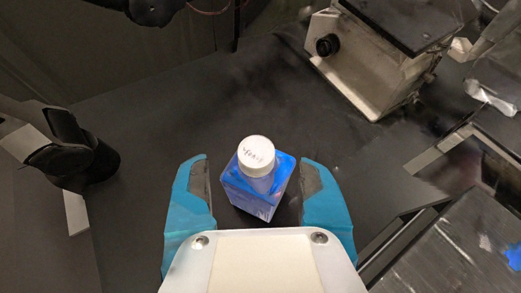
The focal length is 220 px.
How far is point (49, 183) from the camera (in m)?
0.437
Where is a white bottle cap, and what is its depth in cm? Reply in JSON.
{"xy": [263, 151], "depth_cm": 22.3}
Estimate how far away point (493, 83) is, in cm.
29.2
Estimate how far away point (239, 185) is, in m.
0.252
